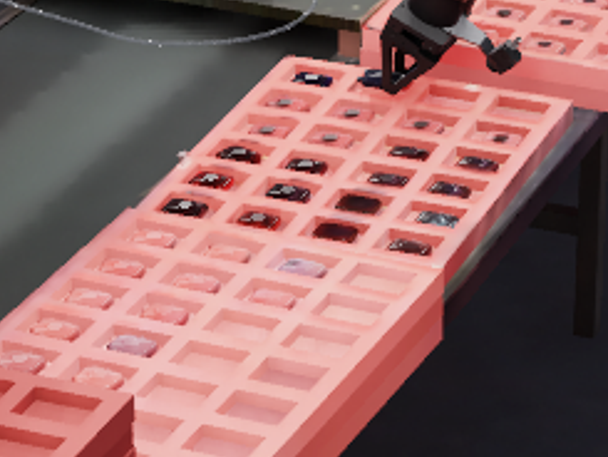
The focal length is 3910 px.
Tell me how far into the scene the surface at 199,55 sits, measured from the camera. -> 432 centimetres
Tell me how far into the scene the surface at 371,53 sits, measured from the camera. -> 426 centimetres
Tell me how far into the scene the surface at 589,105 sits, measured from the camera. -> 418 centimetres
